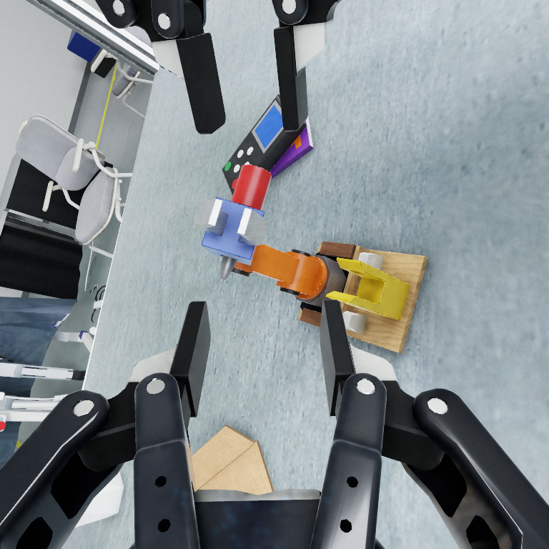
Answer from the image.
Laterally, the manual lies away from the gripper tips by 0.7 inches right.
To bring the tool in line with the point at (427, 365), nudge it right.
Along the tool axis, the manual sits beyond the tool tip by 11.9 inches.
Straight-line range from the fingertips to the point at (295, 196): 10.8 inches.
The point at (500, 279) lies to the gripper's right.
